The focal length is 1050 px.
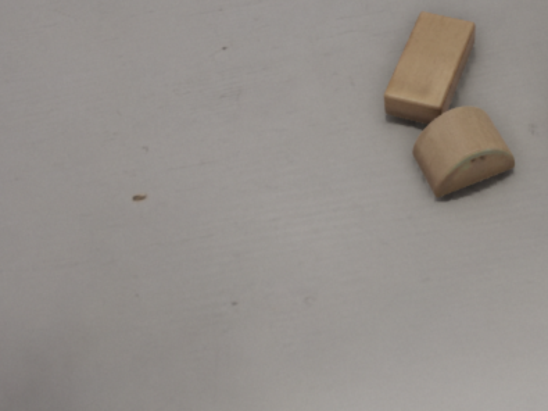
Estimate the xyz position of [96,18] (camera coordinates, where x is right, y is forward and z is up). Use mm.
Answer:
(-103, 612, 108)

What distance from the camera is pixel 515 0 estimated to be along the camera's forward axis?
1.887ft

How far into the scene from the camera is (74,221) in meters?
0.537

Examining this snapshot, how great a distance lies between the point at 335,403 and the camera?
465 mm

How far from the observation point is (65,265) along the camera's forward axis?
0.523 meters

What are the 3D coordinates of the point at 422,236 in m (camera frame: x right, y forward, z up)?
(0.071, 0.503, -0.015)

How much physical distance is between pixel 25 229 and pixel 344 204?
6.36 inches

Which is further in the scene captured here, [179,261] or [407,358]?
[179,261]

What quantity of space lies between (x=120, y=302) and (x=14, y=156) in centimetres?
11.2

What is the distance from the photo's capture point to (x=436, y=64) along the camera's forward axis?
21.16 inches

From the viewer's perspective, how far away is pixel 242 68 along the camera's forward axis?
57.6cm

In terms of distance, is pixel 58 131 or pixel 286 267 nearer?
pixel 286 267

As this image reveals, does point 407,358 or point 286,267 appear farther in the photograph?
point 286,267

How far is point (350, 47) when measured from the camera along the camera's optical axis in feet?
1.881

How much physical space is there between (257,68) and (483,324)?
0.193 metres

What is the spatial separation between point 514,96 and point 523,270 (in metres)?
0.102

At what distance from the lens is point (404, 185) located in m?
0.521
